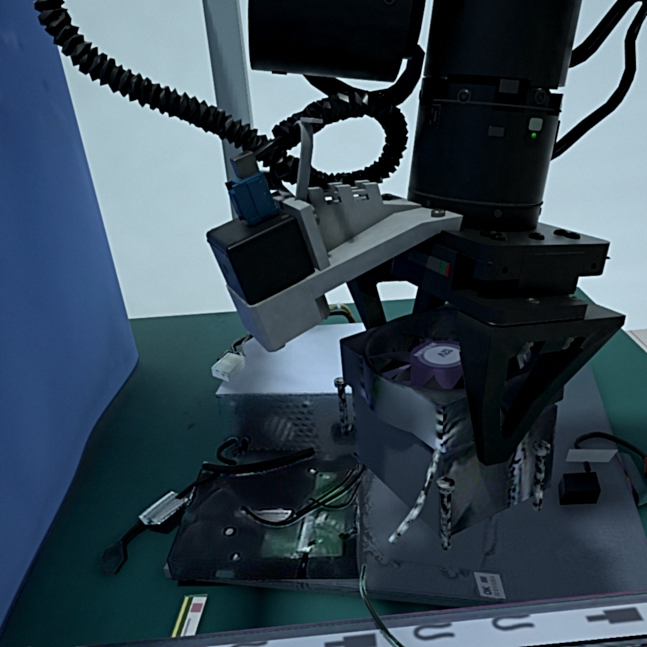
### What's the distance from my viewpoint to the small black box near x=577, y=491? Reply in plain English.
48.3 cm, roughly.

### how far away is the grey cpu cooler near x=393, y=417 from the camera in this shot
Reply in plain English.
It's 27.1 cm away.

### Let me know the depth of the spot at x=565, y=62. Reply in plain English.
About 23.1 cm.

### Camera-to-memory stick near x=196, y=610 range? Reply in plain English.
Roughly 44.4 cm from the viewpoint.

